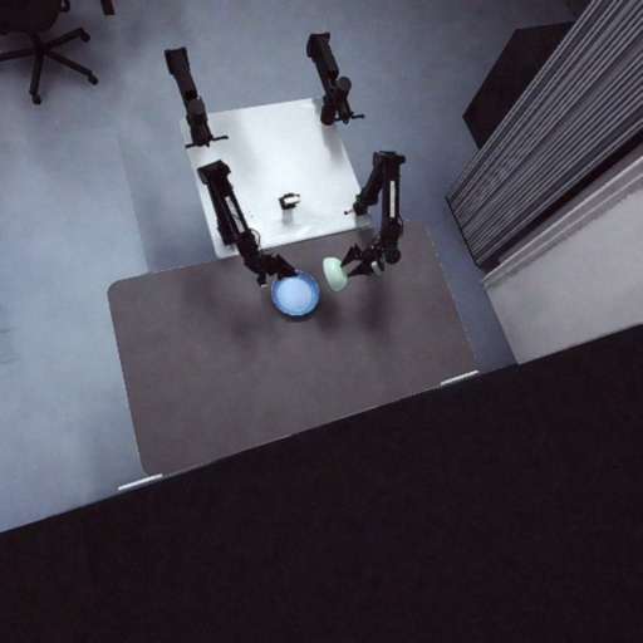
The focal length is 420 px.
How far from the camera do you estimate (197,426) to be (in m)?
1.557

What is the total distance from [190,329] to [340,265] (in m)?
0.636

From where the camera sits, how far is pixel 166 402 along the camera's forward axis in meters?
1.565

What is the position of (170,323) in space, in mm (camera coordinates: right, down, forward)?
(-589, 7, 1652)

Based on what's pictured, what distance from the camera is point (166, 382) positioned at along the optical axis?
62.42 inches

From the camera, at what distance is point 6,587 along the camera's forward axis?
138.8 centimetres

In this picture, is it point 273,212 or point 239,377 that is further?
point 273,212

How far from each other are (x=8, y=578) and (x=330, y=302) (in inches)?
57.98

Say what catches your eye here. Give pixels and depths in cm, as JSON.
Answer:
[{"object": "green bowl", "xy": [330, 264], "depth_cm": 158.6}, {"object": "blue plate", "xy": [285, 299], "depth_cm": 174.6}]

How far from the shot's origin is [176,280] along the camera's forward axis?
1.706 metres

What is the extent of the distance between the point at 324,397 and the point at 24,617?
1.256 metres

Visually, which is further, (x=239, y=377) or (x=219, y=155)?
(x=219, y=155)

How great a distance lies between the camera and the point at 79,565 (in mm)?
1919

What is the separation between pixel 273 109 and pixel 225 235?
769 mm

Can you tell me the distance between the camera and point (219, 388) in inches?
63.28

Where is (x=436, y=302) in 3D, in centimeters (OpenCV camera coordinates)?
(50.1, -8.5, 185.2)

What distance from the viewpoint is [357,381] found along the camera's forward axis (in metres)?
1.696
